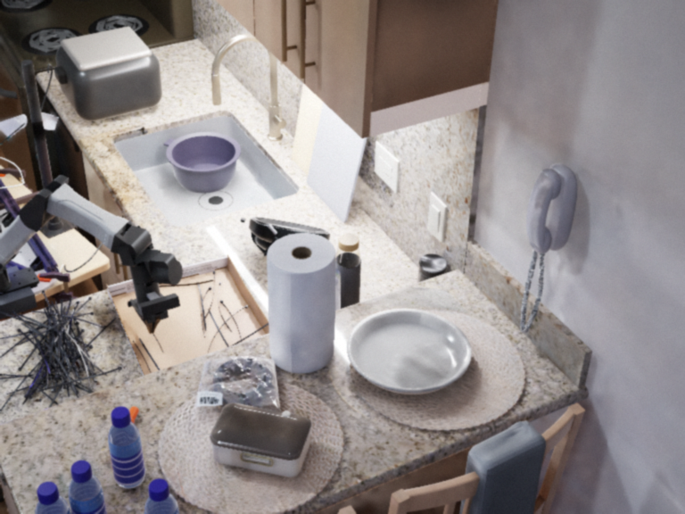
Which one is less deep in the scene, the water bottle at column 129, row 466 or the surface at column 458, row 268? water bottle at column 129, row 466
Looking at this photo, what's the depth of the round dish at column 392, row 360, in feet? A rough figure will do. 8
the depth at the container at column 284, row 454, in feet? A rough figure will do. 7
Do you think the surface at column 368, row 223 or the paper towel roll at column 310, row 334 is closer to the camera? paper towel roll at column 310, row 334
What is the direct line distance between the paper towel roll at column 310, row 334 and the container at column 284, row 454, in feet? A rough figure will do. 1
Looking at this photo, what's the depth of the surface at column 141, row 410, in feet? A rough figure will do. 7
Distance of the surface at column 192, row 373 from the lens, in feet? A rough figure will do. 8
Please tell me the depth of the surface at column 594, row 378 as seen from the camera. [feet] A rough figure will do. 8
